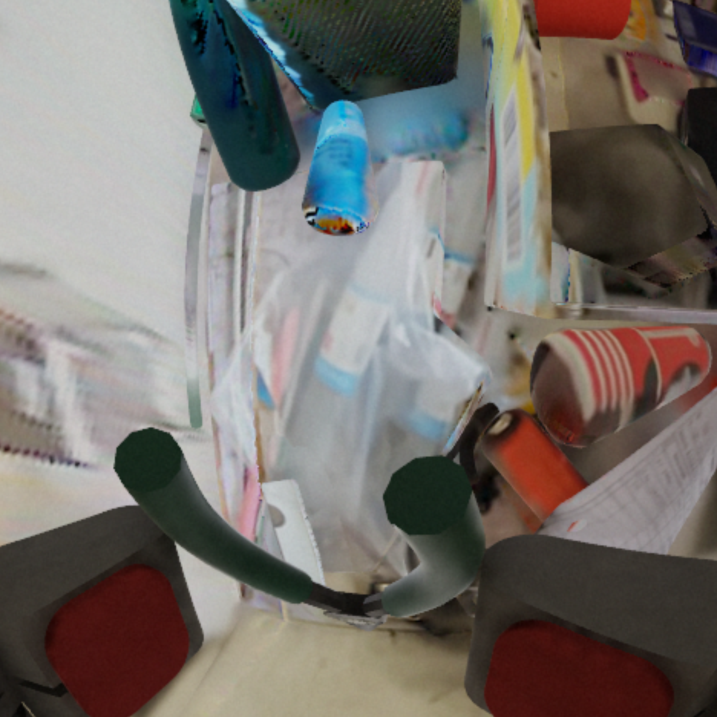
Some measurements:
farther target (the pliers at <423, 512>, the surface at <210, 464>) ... The surface at <210, 464>.
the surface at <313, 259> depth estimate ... 173 mm.
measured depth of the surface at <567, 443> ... 148 mm.
